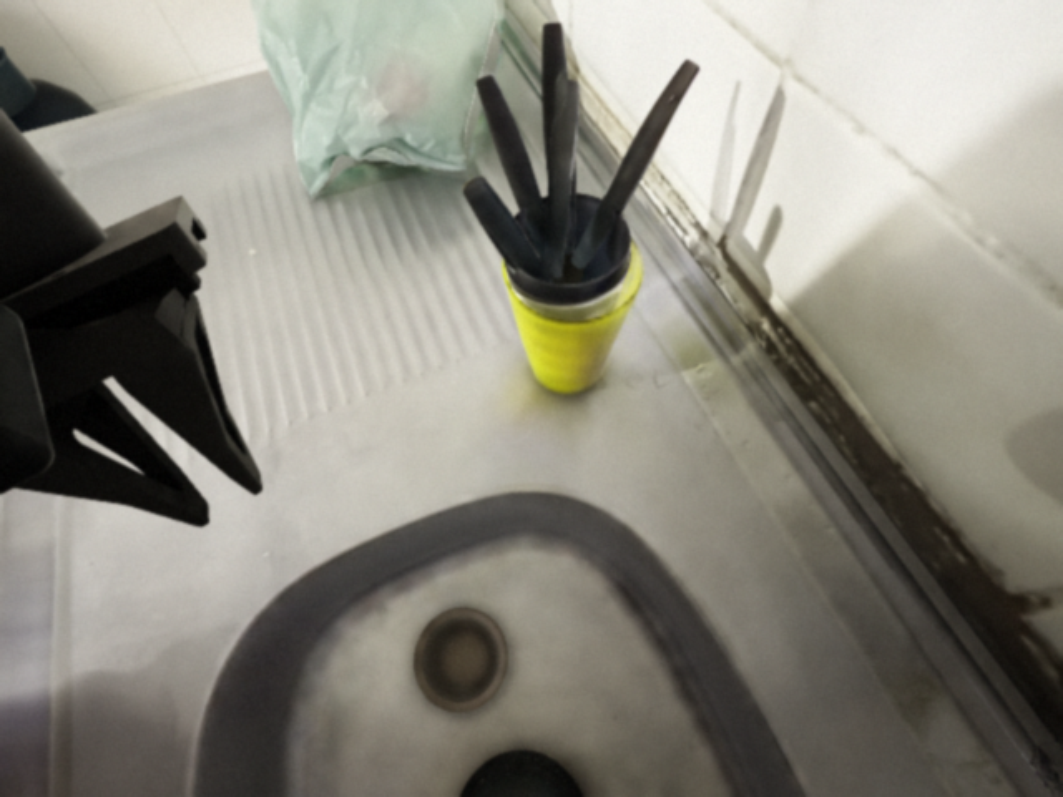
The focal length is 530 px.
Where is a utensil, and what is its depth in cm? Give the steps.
Location: (514, 140)
Endpoints: (484, 75), (544, 241)
Span in the image = √((544 - 484)² + (241 - 75)²) = 177 px
True span ≈ 8.8 cm
Depth = focal length · true span / span in the image = 530 · 8.8 / 177 = 26.4 cm
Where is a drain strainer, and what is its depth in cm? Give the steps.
Location: (444, 651)
Endpoints: (413, 660), (507, 660)
Span in the image = 507 - 413 = 94 px
True span ≈ 6.9 cm
Depth = focal length · true span / span in the image = 530 · 6.9 / 94 = 38.9 cm
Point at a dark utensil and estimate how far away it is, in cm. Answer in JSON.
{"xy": [567, 118], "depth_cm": 26.6}
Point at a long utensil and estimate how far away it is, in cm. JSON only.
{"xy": [552, 53], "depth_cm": 25.0}
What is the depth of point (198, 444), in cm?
17.8
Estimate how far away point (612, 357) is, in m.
0.398
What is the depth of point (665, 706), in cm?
37.8
